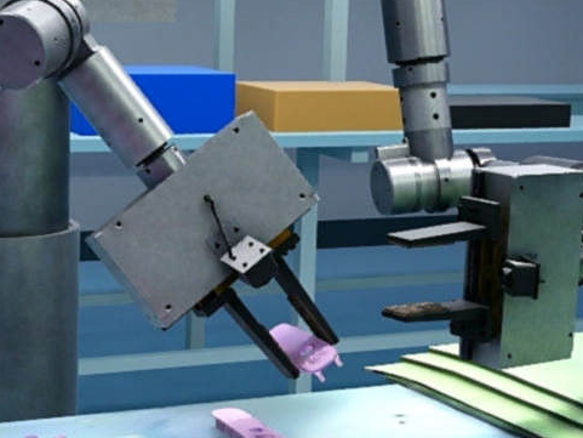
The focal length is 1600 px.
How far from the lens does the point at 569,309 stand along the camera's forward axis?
1.247 m

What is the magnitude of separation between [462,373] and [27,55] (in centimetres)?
53.3

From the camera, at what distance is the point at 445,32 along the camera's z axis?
1644mm

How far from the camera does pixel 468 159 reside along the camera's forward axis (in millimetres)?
1652

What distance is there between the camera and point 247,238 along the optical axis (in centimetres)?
115.3

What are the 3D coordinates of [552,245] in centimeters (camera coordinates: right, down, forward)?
(19.9, 2.0, 122.3)

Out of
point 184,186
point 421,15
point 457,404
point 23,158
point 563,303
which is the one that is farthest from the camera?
point 421,15

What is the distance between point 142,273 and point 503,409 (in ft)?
1.163

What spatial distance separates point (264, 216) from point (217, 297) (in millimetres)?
68

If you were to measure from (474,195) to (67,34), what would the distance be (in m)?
0.331

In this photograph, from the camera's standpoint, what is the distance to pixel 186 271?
3.750 ft

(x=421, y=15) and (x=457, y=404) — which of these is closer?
(x=457, y=404)

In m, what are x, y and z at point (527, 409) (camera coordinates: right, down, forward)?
(0.195, 0.157, 1.319)

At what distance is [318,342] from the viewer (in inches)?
46.85

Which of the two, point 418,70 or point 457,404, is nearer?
point 457,404

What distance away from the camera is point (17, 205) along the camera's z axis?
1.482 metres

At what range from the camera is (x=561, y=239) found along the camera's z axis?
122.9 cm
